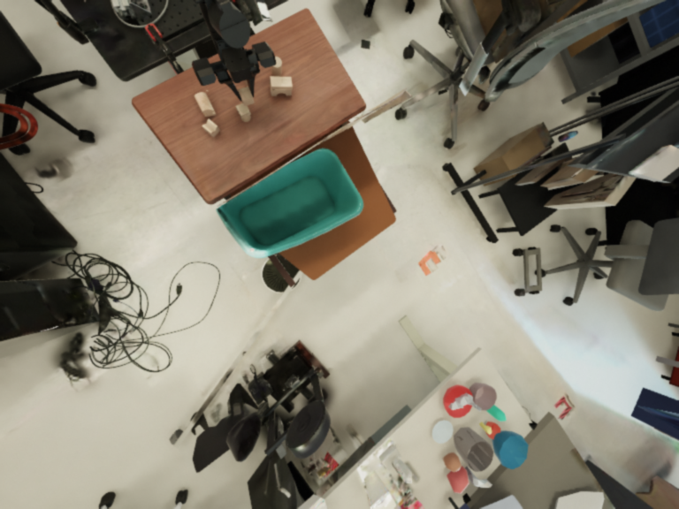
Pick the farther one: the spot at column 479, row 67 or the teal tub at column 267, row 225. The spot at column 479, row 67 is the farther one.
How far off is the black office chair at column 11, row 77 from whoever took this picture? (Unit: centimetres) Depth: 85.8 cm.
Which one is more distant from the lens: the spot at column 371, row 185 or the spot at column 362, row 107? The more distant is the spot at column 371, row 185.
Which is nearer in depth, the spot at column 520, row 154 or the spot at column 342, row 218? The spot at column 342, row 218 is the nearer one.
Depth-wise, how much farther is the spot at column 68, row 293 than the spot at column 263, row 241? (Unit: centimetres) 29.3 cm.
